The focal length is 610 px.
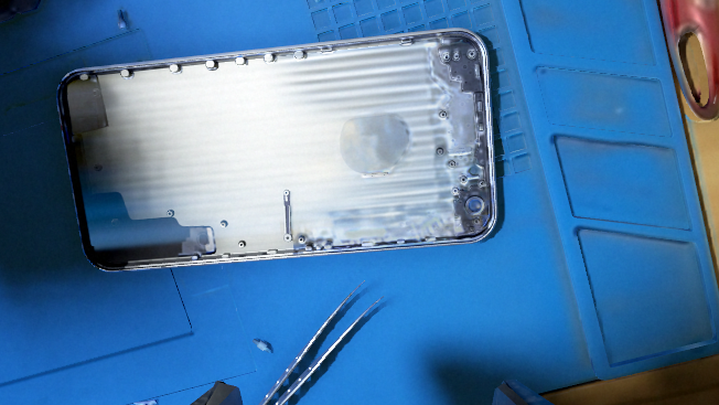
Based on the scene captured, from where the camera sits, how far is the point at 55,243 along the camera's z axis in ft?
0.779

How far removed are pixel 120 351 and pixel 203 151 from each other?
0.297 feet

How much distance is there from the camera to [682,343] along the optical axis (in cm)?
23.4

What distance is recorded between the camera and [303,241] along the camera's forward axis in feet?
0.753

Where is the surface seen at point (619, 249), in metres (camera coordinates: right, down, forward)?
(0.097, 0.018, 0.229)

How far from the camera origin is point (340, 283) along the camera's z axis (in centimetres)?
23.6

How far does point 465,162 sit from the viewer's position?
223 mm

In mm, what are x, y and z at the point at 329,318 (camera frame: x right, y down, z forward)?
(-12, 44, 231)

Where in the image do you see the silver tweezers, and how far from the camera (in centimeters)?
(280, 403), 23.5 centimeters

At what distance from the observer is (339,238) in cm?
23.0

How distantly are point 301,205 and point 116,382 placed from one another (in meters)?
0.108

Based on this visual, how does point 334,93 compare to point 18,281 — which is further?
point 18,281

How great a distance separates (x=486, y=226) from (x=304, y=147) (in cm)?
7.3

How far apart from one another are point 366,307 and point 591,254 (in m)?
0.087

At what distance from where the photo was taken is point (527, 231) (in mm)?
229

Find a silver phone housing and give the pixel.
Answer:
[233,120]

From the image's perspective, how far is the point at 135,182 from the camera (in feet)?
0.754
